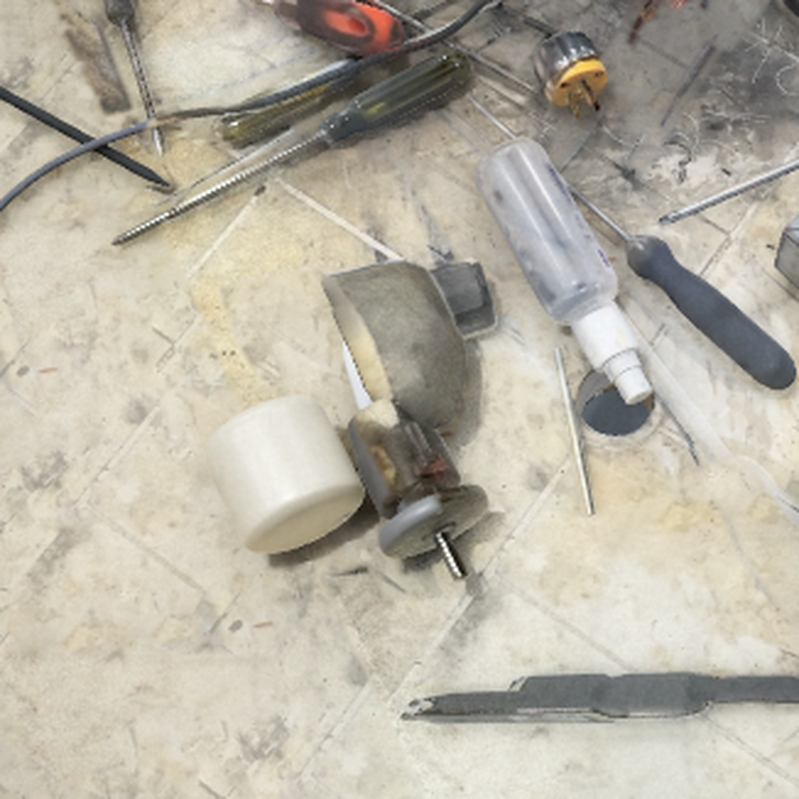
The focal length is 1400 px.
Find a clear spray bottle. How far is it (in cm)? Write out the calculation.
Location: (567, 270)
Endpoints: (496, 147), (588, 306)
Size in pixels = √((588 - 496)² + (306 - 147)²) = 184 px
Actual size ≈ 10.1 cm
Distance from the camera = focal length × actual size / size in pixels = 1400 × 10.1 / 184 = 76.8 cm
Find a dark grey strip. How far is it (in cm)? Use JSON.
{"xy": [572, 697], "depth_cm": 69.0}
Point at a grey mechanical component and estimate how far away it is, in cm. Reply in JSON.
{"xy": [410, 371], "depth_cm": 70.6}
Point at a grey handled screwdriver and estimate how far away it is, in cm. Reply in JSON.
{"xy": [738, 334], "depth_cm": 73.8}
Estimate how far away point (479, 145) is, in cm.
80.2
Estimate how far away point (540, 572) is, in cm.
72.2
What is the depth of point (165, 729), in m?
0.702
